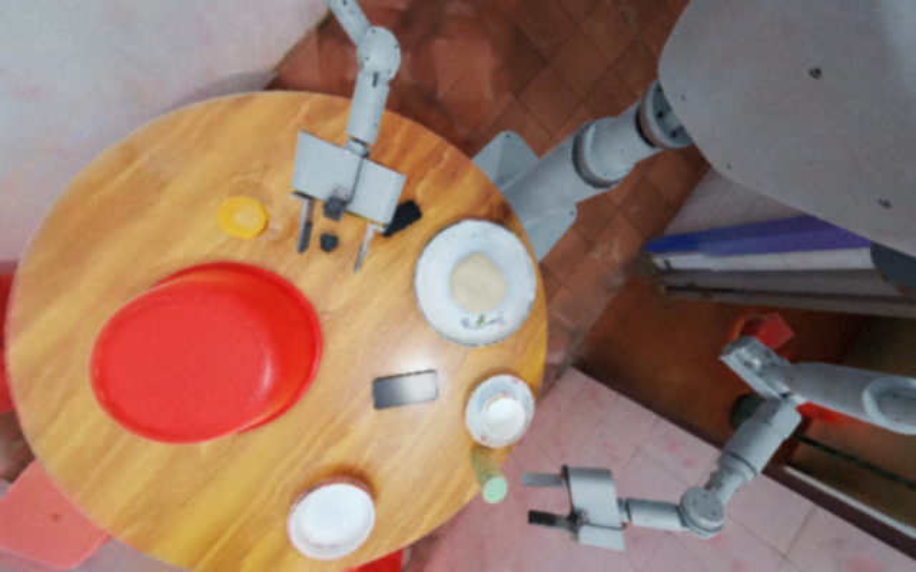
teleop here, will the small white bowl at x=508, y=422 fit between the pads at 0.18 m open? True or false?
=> true
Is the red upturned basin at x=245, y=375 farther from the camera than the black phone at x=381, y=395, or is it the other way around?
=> the black phone
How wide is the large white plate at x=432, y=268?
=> 0.339 m
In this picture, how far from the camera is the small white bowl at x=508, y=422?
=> 0.740 m
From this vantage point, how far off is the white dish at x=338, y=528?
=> 0.660 m
